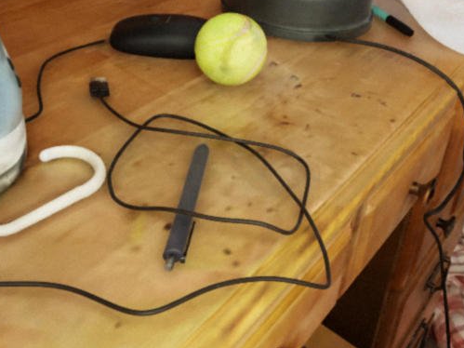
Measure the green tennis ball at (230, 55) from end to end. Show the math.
True size ≈ 6.1 cm
Endpoints: (230, 13), (230, 85)
Size in pixels = 85 − 13 = 72 px
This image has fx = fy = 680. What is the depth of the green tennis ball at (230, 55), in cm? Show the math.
Distance from the camera = focal length × true size / size in pixels = 680 × 6.1 / 72 = 57.6 cm
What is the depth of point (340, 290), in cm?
60.2
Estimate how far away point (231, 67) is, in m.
0.573
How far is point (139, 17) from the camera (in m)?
0.659
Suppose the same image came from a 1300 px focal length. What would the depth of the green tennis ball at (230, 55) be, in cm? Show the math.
Distance from the camera = focal length × true size / size in pixels = 1300 × 6.1 / 72 = 110.1 cm
